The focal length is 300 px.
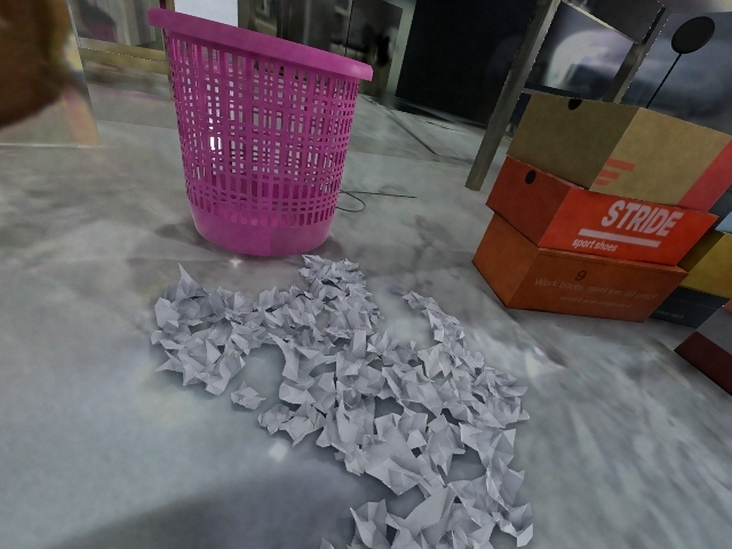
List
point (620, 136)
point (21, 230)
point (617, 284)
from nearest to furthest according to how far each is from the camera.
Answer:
1. point (620, 136)
2. point (21, 230)
3. point (617, 284)

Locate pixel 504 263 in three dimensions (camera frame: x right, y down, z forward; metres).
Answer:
(0.276, -0.022, 0.601)

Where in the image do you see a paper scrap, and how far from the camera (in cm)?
(395,429), 31.6 cm

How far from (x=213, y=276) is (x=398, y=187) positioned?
813 millimetres

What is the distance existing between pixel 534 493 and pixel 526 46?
52.49 inches

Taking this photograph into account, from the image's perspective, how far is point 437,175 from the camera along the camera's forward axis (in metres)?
1.431

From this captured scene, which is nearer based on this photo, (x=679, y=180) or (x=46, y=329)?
(x=46, y=329)

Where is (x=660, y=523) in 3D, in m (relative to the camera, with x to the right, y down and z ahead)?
(0.300, 0.253, 0.308)

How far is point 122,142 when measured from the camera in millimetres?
900

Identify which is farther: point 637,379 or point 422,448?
point 637,379

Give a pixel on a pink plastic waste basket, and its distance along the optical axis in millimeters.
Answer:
[246,208], 482 millimeters

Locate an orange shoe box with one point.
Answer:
(638, 236)

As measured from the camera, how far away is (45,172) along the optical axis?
64.7cm

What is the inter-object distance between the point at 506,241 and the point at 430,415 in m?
0.397

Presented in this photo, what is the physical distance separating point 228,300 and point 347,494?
0.941ft

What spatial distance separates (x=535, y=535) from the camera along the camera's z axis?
0.902ft

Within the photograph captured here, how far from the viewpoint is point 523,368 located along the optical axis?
0.454 metres

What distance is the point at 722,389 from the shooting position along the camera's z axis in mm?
516

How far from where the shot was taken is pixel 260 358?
1.216ft

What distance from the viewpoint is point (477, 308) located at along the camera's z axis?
564mm
